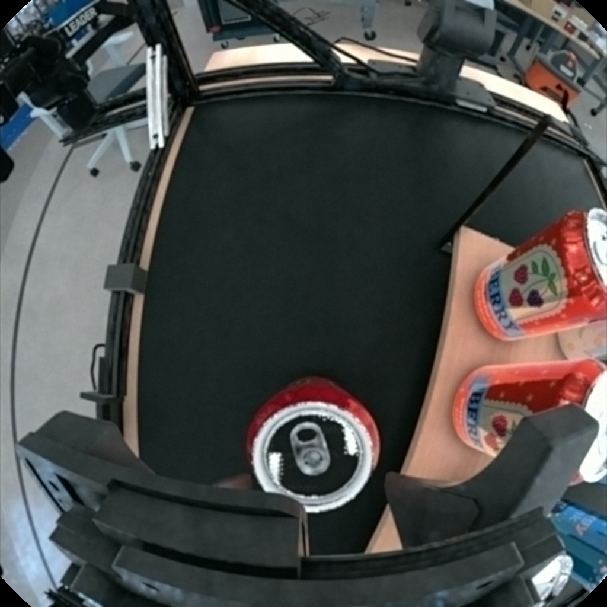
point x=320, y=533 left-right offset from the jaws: right: 0.6 centimeters
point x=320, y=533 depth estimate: 20.3 centimeters
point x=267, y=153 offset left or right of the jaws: left: 5.7 centimeters
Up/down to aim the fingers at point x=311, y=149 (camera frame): up
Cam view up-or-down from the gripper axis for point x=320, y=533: down
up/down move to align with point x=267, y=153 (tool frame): up: 22.3 centimeters
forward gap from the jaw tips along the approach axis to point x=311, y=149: 21.9 centimeters
